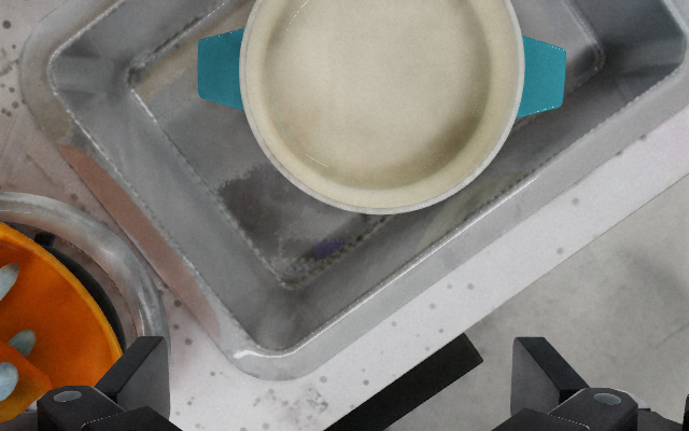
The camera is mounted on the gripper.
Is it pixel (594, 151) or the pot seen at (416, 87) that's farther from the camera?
Ranking pixel (594, 151) and the pot seen at (416, 87) by depth, the farther comes out as the pot seen at (416, 87).
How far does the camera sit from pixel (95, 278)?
Pixel (95, 278) lies at roughly 299 mm from the camera.
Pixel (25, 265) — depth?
The z-distance from the camera to pixel (25, 265) is 285 mm.
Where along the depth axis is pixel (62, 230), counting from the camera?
In this image, the depth of pixel (62, 230) is roughly 291 mm.
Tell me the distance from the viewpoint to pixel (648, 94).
The depth of pixel (648, 94) is 296 mm.
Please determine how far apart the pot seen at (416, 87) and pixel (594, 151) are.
Going straight from the pot seen at (416, 87) to pixel (594, 151) covers 100 mm.
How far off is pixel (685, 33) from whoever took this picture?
Along the camera's viewing axis, pixel (685, 33) is 293 mm out.
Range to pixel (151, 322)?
The estimated depth of pixel (151, 322) from the camera is 299 mm.
